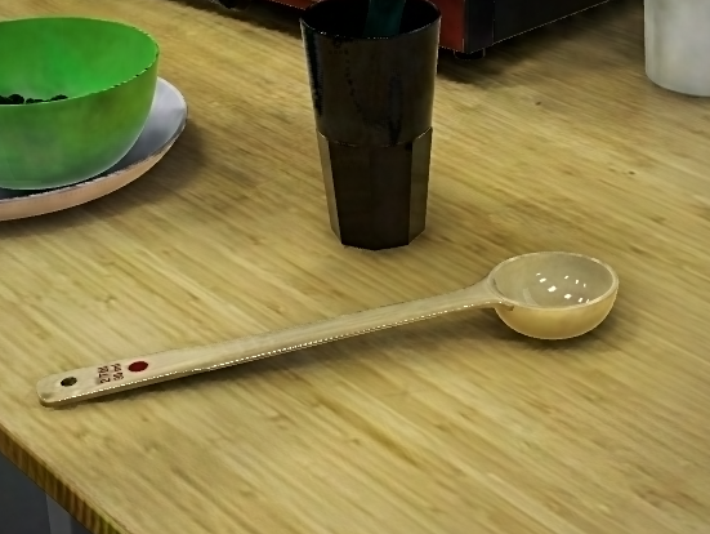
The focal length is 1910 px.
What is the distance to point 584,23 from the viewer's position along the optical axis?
1405 mm

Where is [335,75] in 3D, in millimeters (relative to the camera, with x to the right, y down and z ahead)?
(-10, -102, 1022)

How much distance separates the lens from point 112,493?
862 millimetres

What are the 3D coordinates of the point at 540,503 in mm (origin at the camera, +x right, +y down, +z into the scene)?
(82, 104, 841)

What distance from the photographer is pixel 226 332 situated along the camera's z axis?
3.266 feet

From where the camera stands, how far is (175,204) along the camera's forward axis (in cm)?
114.3

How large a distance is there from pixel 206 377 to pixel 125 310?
90 millimetres

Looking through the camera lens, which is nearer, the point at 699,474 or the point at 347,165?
the point at 699,474

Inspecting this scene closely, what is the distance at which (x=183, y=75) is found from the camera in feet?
4.393

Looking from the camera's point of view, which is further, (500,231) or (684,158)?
(684,158)

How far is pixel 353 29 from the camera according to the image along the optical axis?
1.077m

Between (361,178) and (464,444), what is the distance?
0.214 metres

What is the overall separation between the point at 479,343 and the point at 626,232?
0.154m

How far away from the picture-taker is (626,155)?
118.3cm

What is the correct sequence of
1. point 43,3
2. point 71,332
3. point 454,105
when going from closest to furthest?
1. point 71,332
2. point 454,105
3. point 43,3

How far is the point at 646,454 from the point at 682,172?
324mm

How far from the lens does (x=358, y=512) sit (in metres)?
0.840
